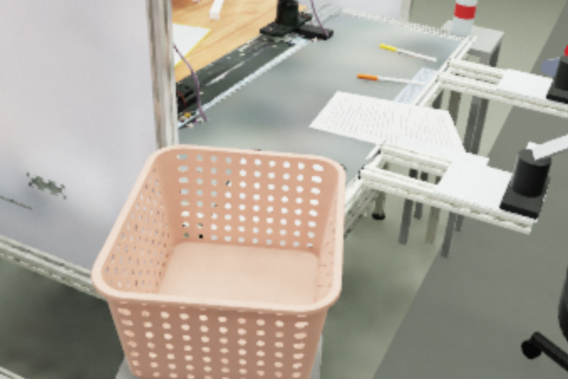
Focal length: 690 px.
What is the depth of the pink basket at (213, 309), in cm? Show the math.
Physical size ≈ 28.9 cm
Opposite edges: (97, 256), (341, 274)
Size in pixels = sqrt((341 - 97)^2 + (274 - 256)^2) = 245 px
Depth = focal length * physical size / size in pixels = 690 * 28.9 / 245 = 81.4 cm
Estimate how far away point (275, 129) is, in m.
1.469
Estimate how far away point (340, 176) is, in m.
1.003
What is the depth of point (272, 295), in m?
1.023
